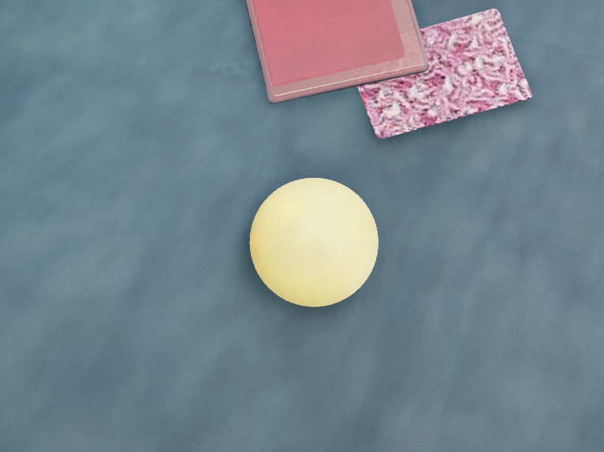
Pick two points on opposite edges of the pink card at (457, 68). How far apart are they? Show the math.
Real span ~ 8.5 cm
Edge pixels: (361, 95), (514, 52)
Apparent span = sqrt((514 - 361)**2 + (95 - 52)**2) = 159 px
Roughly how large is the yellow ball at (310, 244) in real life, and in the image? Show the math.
Real span ~ 6.1 cm
Edge pixels: (268, 287), (359, 196)
Apparent span = sqrt((359 - 268)**2 + (287 - 196)**2) = 129 px
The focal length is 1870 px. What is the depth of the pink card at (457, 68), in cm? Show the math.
Distance from the camera = focal length * real span / apparent span = 1870 * 8.5 / 159 = 100.0 cm
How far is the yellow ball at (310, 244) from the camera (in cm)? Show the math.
Distance from the camera = focal length * real span / apparent span = 1870 * 6.1 / 129 = 88.4 cm
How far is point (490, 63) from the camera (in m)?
0.977
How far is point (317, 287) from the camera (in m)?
0.885
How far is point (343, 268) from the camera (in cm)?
88.3
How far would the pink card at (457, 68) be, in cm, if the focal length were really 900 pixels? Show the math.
Distance from the camera = focal length * real span / apparent span = 900 * 8.5 / 159 = 48.1 cm
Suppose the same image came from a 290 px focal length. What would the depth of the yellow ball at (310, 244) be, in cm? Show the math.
Distance from the camera = focal length * real span / apparent span = 290 * 6.1 / 129 = 13.7 cm
